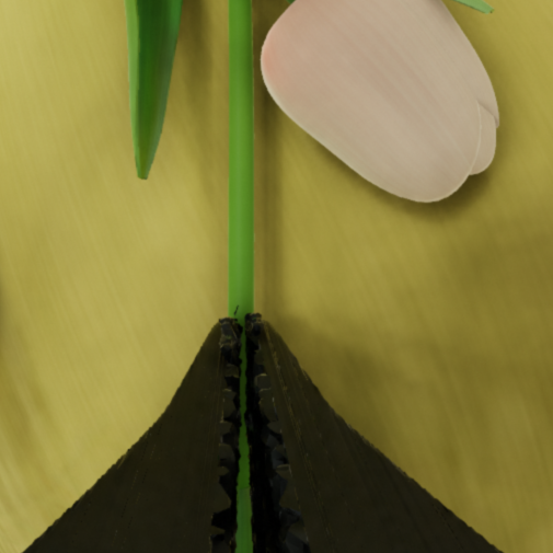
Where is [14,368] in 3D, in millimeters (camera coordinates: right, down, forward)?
(-92, 36, 134)

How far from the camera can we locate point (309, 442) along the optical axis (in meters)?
0.046

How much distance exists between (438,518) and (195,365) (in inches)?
1.61

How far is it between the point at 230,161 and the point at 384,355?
0.054 meters

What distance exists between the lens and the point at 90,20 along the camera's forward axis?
108mm

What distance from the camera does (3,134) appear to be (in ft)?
0.408

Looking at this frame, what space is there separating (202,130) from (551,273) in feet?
0.291

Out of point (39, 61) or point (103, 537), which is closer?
point (103, 537)

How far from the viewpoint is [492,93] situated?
0.063 meters

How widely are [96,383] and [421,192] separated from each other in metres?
0.105

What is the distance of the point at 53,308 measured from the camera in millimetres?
124

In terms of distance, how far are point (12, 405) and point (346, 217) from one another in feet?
0.446

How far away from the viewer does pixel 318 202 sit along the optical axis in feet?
0.315

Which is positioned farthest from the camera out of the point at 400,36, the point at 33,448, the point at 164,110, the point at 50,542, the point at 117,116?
the point at 33,448

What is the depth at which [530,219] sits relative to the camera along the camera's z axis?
8.3 centimetres

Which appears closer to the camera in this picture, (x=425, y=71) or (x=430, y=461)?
(x=425, y=71)

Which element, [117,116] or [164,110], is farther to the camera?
[117,116]

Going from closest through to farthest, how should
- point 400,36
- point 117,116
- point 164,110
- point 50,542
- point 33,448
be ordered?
point 50,542 < point 400,36 < point 164,110 < point 117,116 < point 33,448

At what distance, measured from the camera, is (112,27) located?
0.106m

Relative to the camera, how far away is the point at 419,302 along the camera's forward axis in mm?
92

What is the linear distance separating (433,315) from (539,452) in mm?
46

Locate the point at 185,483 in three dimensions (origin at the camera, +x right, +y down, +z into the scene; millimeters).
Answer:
(-8, 20, 38)

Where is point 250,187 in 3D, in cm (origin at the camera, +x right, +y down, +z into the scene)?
(-0.5, -1.7, 8.4)
